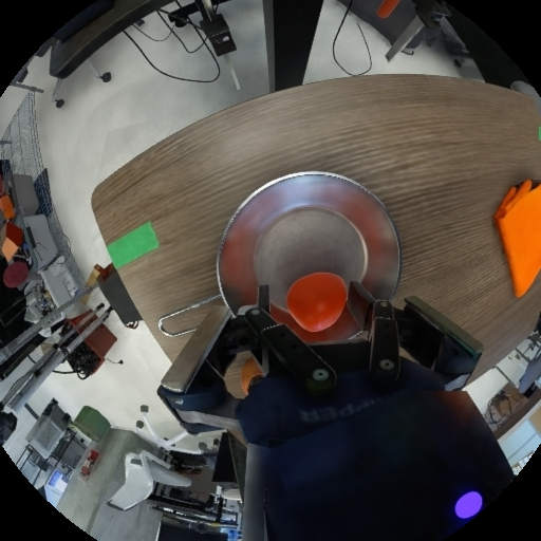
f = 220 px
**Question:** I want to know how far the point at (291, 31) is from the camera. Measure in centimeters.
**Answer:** 21.2cm.

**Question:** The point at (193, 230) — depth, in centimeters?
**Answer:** 16.5cm.

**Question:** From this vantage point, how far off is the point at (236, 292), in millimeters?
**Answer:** 163mm.

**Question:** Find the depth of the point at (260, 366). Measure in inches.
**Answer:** 4.3in.

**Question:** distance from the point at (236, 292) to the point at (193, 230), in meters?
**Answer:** 0.059m.

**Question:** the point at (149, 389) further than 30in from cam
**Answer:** Yes.

